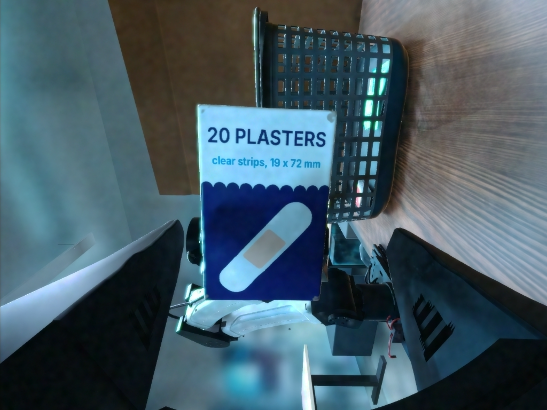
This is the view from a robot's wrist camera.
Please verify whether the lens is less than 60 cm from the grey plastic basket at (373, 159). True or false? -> true
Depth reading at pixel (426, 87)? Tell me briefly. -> That's 40.0 cm.
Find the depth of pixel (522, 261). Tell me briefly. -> I'd say 24.4 cm.
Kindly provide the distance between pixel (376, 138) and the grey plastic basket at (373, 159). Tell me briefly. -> Approximately 4.1 cm.
